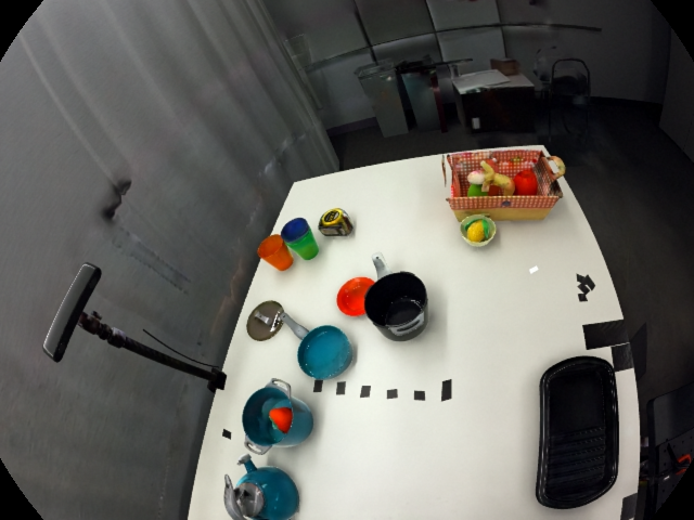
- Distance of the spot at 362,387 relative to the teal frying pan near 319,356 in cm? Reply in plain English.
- It's about 12 centimeters.
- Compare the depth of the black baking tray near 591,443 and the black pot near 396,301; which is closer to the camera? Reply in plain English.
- It looks like the black baking tray is nearer.
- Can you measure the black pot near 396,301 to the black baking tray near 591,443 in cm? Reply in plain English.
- Somewhere around 48 centimeters.
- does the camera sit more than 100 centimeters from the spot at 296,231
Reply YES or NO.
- NO.
